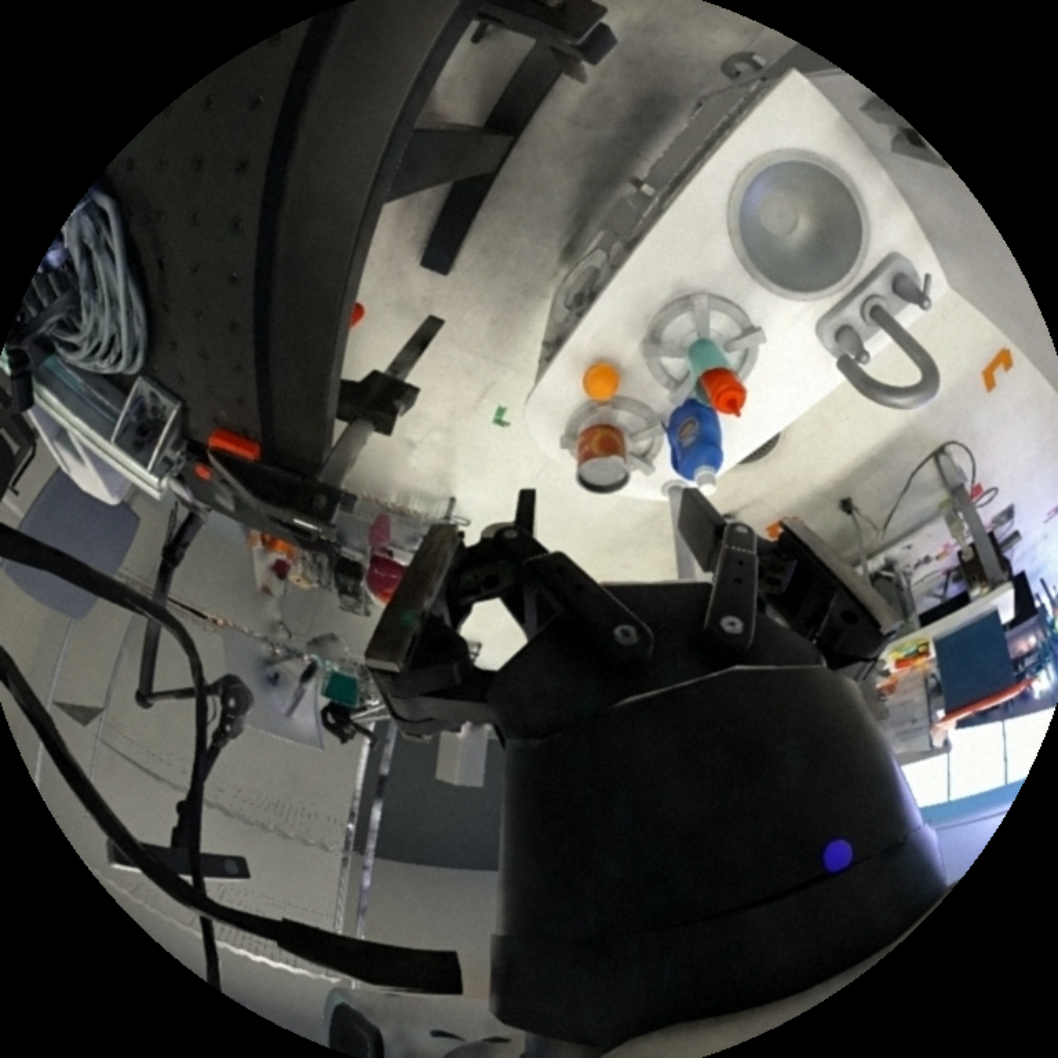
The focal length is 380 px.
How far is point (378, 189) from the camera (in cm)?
8.9
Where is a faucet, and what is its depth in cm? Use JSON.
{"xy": [904, 400], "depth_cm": 18.8}
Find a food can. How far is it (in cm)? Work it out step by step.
Location: (597, 441)
Edges: (577, 448), (627, 445)
Span in the image = √((627 - 577)² + (448 - 445)²) = 50 px
Actual span ≈ 6.1 cm
Distance from the camera = focal length × actual span / span in the image = 380 × 6.1 / 50 = 46.4 cm
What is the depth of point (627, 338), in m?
0.371
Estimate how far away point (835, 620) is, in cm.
7.6
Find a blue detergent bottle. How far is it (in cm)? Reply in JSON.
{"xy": [700, 424], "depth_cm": 38.6}
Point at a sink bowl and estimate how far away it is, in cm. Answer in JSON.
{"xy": [802, 254], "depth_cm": 26.8}
